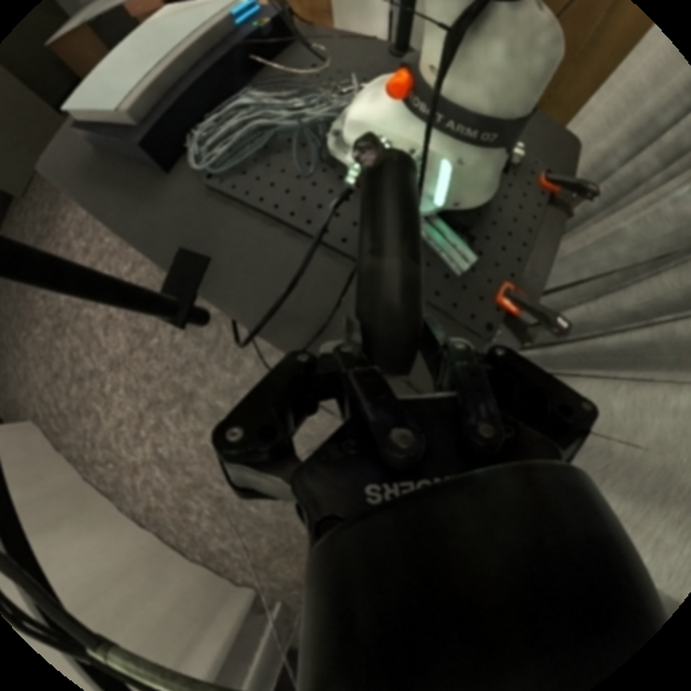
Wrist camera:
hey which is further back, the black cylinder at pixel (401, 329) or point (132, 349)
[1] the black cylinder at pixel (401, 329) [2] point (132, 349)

2

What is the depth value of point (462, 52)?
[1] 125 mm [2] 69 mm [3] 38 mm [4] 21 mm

1

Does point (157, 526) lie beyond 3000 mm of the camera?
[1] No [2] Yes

1

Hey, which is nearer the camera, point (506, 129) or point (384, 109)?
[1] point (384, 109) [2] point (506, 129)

2

